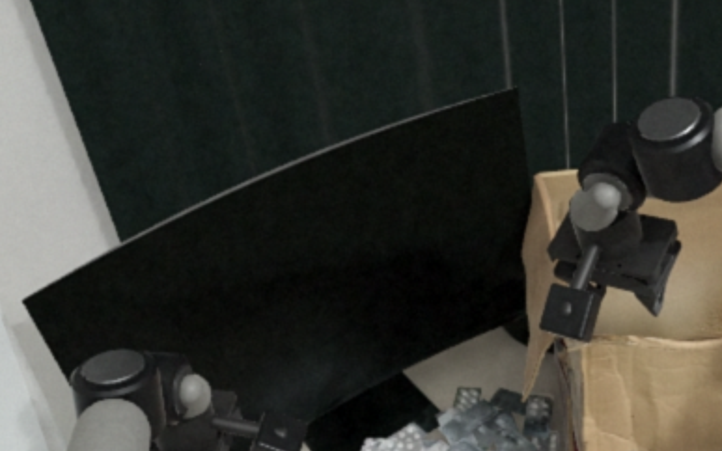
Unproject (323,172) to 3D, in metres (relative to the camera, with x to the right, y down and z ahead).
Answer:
(-0.041, -0.060, 1.036)

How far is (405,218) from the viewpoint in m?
1.122

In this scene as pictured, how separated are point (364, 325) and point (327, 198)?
20.1 centimetres

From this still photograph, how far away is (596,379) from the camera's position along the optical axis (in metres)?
0.925

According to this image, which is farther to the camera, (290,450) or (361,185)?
(361,185)

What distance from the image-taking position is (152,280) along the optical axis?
3.179 feet

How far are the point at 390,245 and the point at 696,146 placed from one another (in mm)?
540

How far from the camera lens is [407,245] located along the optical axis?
3.750 ft

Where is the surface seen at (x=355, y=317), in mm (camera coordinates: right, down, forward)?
(-6, 116, 1158)

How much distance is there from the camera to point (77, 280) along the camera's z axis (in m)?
0.913

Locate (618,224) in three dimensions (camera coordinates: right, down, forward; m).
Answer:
(0.217, -0.001, 0.761)

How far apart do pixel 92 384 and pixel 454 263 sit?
59.6 centimetres

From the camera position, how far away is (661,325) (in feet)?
4.245

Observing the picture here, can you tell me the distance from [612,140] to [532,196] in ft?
1.560

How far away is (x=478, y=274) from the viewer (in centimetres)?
121.7

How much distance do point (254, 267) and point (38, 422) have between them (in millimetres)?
307

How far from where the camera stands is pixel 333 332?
115.0cm

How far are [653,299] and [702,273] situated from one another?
0.495m

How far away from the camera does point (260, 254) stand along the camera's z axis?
103.9 centimetres
